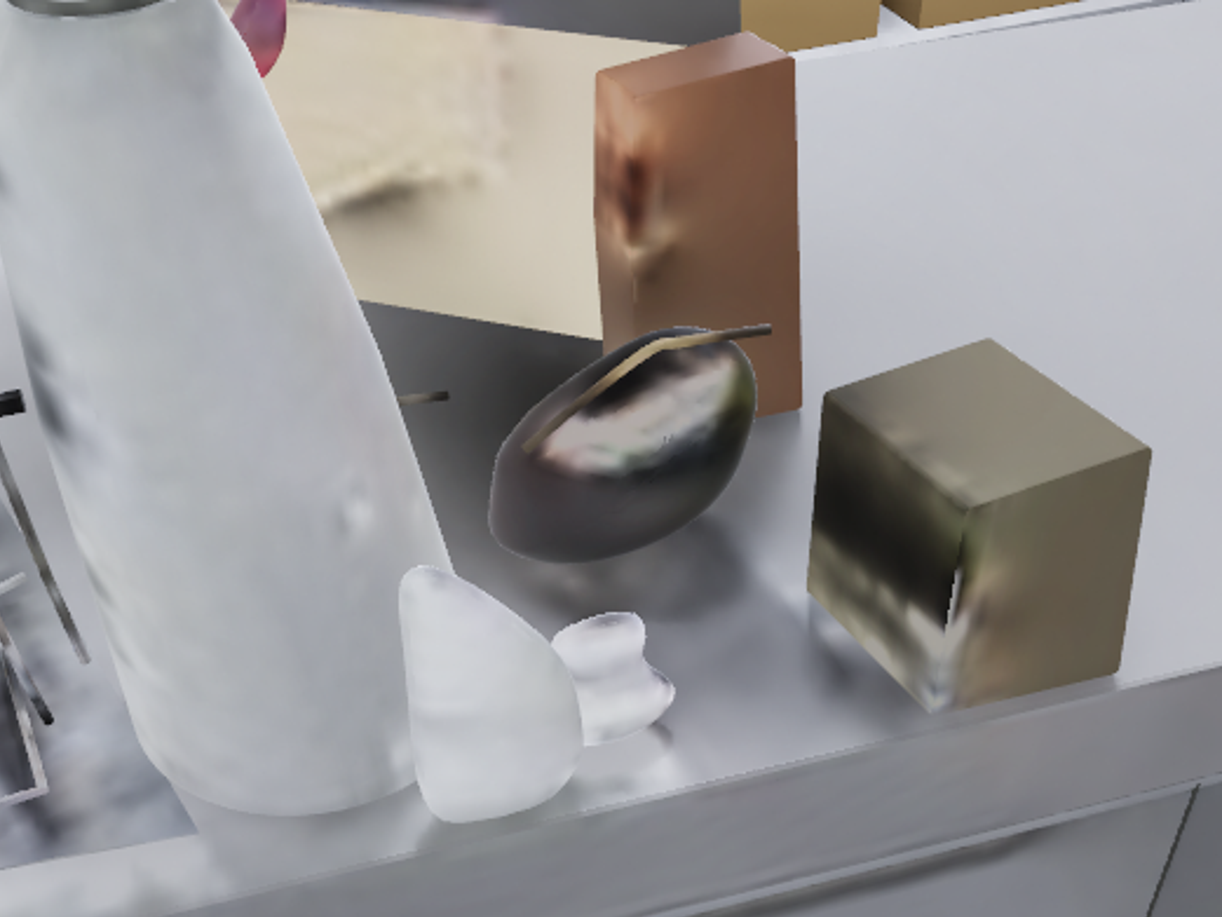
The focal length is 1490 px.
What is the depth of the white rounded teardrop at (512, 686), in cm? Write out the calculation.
True size ~ 4.1 cm
Edge pixels: (408, 697), (574, 681)
Size in the image = sqrt((574 - 408)**2 + (697 - 681)**2) = 167 px
Depth = focal length * true size / size in the image = 1490 * 4.1 / 167 = 36.6 cm
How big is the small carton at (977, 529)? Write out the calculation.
True size ~ 10.0 cm
Edge pixels: (962, 710), (994, 340)
Size in the image = sqrt((994 - 962)**2 + (710 - 340)**2) = 371 px
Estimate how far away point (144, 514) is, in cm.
33.6
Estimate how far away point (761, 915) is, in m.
0.435
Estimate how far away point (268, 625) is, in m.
0.353
